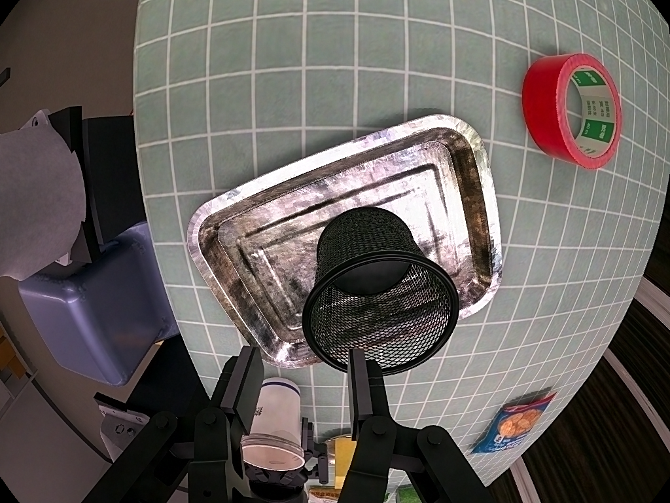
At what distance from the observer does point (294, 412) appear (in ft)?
0.892

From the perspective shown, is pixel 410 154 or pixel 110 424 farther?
pixel 110 424

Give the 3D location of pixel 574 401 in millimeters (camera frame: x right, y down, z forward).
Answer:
(835, 520, 609)

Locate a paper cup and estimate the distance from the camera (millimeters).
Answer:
(249, 450), 248 millimeters

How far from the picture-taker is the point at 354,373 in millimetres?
104

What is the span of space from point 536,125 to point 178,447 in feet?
0.998

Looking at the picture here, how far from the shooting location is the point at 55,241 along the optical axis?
0.180 m

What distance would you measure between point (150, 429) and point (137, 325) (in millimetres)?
406

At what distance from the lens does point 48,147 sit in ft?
0.497

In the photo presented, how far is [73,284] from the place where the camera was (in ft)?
0.810

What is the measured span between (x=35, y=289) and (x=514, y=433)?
32.19 inches

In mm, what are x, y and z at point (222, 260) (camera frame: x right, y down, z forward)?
(-100, 8, 233)

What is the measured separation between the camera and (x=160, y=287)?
1.444 feet

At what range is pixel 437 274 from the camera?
0.444 feet

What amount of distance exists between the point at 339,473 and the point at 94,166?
0.498 metres

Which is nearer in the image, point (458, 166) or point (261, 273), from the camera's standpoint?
point (458, 166)

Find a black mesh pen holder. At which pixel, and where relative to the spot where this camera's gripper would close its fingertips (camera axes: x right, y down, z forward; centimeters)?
[362, 238], offset (3.1, -6.2, 4.5)

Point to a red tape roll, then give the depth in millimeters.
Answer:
(543, 86), 148 millimeters

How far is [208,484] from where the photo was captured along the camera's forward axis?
5.3cm

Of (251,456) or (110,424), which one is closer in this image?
(251,456)
